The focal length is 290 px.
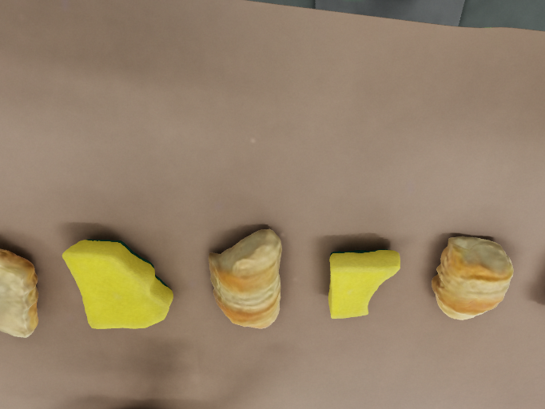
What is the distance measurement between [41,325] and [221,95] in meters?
0.28

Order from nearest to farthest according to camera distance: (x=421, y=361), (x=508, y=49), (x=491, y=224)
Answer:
1. (x=508, y=49)
2. (x=491, y=224)
3. (x=421, y=361)

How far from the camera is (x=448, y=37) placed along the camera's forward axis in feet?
0.52

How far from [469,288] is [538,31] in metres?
0.17

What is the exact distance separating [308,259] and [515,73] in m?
0.19

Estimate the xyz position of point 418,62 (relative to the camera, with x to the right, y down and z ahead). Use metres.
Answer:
(0.090, -0.086, 0.165)

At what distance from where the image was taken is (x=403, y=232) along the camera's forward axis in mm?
224

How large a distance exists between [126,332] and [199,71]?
0.26 metres

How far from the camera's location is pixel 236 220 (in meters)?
0.23

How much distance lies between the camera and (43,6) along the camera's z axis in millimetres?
167

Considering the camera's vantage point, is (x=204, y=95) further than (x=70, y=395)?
No

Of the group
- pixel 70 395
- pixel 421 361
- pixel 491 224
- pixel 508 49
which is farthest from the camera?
pixel 70 395

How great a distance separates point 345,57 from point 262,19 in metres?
0.05

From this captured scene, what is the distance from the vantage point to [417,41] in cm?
15.9

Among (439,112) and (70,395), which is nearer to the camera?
(439,112)

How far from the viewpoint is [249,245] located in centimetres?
21.9

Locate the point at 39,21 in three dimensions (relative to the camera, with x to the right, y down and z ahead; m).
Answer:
(-0.127, -0.102, 0.171)

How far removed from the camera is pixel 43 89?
7.44 inches

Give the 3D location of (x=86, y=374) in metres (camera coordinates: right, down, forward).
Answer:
(-0.195, 0.181, 0.333)

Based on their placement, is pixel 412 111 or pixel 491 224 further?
pixel 491 224

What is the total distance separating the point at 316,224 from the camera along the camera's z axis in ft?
0.74

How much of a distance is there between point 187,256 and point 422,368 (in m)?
0.28

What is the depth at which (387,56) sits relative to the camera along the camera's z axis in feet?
0.54
